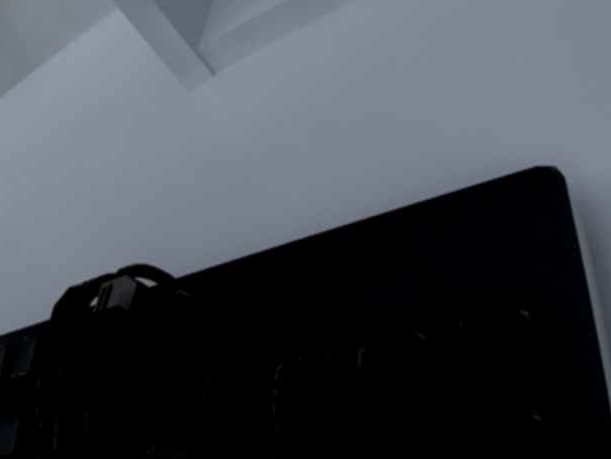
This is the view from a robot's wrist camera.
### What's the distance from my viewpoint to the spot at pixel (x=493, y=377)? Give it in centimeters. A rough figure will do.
About 10 cm from the camera.

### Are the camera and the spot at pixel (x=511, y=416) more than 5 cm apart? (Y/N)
Y

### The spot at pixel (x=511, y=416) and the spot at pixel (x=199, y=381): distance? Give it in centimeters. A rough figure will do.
Close to 8 cm.

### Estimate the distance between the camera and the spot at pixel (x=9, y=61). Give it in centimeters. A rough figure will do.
55 cm from the camera.

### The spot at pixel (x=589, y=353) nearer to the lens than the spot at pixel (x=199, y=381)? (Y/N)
Y

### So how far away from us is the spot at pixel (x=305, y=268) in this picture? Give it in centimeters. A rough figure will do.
That's 15 cm.

